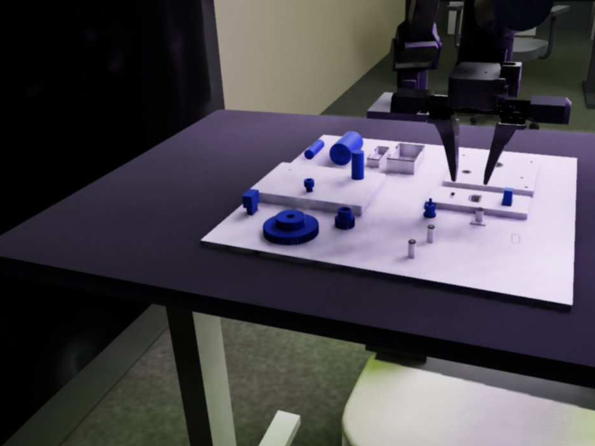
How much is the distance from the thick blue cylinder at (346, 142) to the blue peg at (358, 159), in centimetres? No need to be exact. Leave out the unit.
10
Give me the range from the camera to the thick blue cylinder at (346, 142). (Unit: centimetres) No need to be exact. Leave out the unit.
84
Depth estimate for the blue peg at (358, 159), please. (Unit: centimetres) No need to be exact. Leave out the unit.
75
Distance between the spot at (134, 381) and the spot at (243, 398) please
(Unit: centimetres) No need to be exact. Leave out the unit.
34
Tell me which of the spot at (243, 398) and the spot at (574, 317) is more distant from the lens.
spot at (243, 398)
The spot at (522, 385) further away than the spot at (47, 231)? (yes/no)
yes
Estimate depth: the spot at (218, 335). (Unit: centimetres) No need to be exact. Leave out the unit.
105
